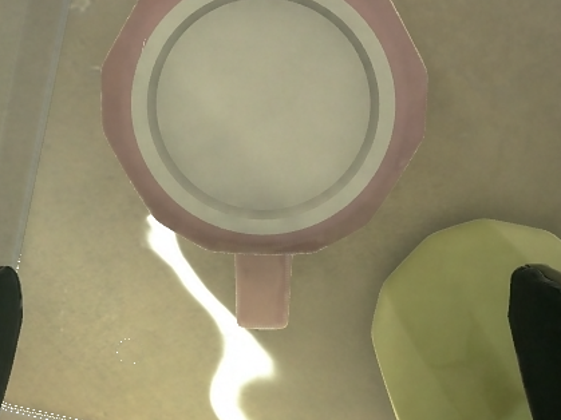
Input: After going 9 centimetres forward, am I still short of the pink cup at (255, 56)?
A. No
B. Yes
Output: A.
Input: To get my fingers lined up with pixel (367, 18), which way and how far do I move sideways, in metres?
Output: right 0.020 metres
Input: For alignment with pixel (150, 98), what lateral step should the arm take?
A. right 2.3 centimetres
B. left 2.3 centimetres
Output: B.
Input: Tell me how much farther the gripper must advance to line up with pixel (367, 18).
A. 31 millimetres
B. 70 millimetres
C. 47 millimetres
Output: C.
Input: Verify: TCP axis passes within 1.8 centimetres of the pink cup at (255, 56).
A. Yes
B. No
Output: A.
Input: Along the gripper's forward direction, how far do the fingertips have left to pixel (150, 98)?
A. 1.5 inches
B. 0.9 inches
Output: A.
